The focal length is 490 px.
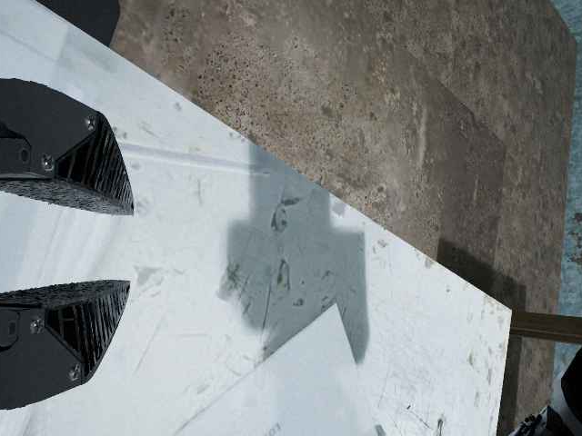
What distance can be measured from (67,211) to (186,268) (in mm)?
92

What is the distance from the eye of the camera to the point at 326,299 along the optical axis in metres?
0.418

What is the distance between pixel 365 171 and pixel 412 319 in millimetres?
1185

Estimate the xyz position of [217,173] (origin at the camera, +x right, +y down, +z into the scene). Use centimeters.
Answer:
(-5.2, -3.2, 34.8)

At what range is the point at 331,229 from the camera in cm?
42.6

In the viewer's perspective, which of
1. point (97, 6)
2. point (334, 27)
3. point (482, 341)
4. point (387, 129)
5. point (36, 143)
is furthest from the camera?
point (387, 129)

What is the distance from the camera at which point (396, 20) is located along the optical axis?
181.6 centimetres

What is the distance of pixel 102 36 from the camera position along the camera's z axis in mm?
764

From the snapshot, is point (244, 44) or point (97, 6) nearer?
point (97, 6)

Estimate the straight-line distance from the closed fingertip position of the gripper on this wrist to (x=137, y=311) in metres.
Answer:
0.119

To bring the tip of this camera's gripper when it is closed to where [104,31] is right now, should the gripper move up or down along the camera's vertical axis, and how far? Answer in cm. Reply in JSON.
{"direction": "up", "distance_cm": 30.6}

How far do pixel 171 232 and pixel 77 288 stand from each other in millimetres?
160

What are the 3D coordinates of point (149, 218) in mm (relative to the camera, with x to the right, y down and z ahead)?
(-90, 0, 311)

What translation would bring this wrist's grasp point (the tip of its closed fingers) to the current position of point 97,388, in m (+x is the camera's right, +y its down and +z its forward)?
(-0.045, 0.088, 0.088)

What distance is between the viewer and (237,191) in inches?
14.15

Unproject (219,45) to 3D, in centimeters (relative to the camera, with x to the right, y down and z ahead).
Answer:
(-18.6, -44.9, 127.1)

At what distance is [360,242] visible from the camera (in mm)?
452

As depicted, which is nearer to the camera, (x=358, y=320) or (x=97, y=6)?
(x=358, y=320)

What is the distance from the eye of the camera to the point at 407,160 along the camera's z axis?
1824mm

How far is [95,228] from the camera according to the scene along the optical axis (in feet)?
0.914

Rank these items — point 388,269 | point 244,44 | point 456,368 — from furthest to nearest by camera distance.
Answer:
point 244,44 > point 456,368 > point 388,269

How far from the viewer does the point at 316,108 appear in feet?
4.935

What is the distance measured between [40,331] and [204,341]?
0.719ft

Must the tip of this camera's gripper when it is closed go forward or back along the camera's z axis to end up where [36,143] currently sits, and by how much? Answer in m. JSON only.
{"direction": "back", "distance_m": 0.075}

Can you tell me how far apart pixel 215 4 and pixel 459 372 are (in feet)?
3.575

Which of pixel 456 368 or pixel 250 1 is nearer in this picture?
pixel 456 368

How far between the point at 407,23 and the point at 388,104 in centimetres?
36.6
